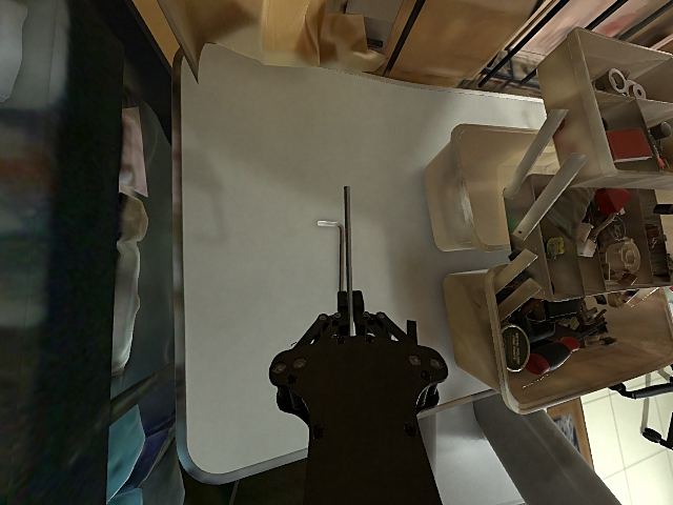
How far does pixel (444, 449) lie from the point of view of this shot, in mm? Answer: 554 mm.
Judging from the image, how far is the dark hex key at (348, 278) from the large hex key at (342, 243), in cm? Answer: 14.6 cm.
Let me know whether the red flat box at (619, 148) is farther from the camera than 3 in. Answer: Yes.
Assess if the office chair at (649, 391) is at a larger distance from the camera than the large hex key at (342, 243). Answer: Yes.
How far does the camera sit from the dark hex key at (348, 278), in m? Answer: 0.155 m.
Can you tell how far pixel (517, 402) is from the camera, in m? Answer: 0.242 m.
